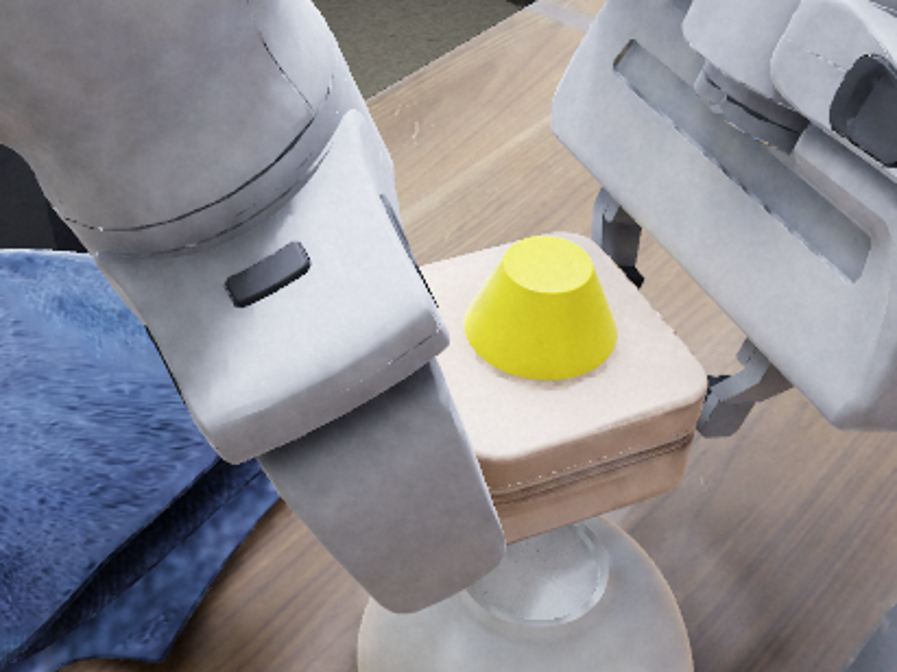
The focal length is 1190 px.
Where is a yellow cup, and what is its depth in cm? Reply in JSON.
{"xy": [533, 321], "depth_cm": 39.8}
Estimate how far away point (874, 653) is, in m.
0.500
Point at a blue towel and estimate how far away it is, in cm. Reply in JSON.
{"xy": [36, 546], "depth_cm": 52.8}
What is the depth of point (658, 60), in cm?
44.2
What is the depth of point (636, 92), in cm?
44.9
